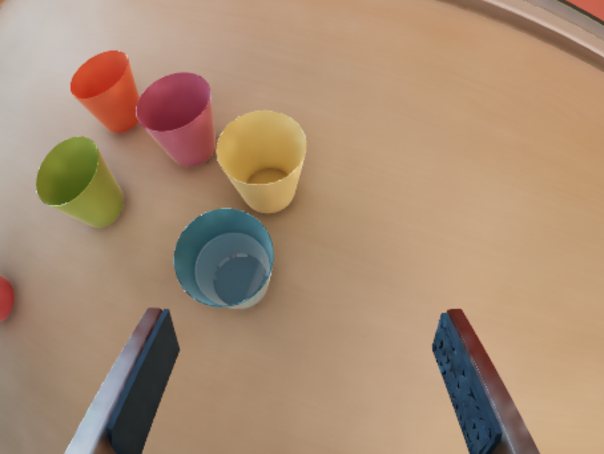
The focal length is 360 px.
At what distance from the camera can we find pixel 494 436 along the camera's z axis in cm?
7.2

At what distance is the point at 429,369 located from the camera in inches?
12.01

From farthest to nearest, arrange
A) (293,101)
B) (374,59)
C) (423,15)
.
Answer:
(423,15) > (374,59) > (293,101)

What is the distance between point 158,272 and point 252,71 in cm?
27.4

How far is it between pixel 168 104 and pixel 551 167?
468 mm

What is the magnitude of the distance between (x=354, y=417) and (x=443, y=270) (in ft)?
0.539

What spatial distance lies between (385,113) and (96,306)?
15.22 inches

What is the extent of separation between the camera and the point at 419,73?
0.435m

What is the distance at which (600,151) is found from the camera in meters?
0.397

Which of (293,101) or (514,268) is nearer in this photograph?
(514,268)

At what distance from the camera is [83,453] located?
6.5 centimetres

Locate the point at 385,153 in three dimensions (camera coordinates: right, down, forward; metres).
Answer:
(0.092, -0.081, 0.388)

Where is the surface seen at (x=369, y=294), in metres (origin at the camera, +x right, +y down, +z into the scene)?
(0.063, 0.064, 0.332)

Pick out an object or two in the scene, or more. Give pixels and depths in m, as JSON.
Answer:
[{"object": "blue plastic cup", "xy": [233, 241], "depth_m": 0.303}, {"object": "purple plastic cup", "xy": [192, 131], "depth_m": 0.316}, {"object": "yellow plastic cup", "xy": [280, 143], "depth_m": 0.341}, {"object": "green plastic cup", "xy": [89, 187], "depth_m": 0.284}, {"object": "orange-red plastic cup", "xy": [117, 113], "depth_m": 0.363}]

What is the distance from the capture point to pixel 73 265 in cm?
34.0

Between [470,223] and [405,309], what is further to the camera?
[470,223]

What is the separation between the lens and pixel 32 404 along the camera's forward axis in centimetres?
28.3

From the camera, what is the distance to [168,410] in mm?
291
